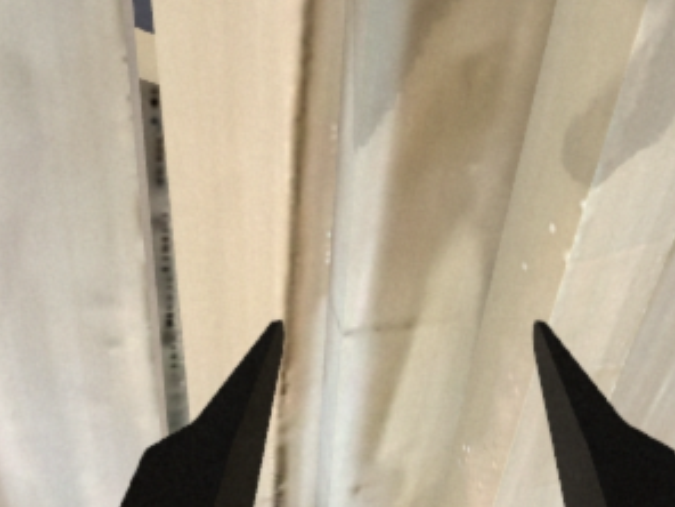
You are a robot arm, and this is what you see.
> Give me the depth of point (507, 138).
14cm
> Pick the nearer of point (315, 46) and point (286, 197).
point (315, 46)
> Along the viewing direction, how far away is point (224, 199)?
16cm
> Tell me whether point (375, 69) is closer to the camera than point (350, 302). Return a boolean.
true
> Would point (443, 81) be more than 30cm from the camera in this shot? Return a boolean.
false
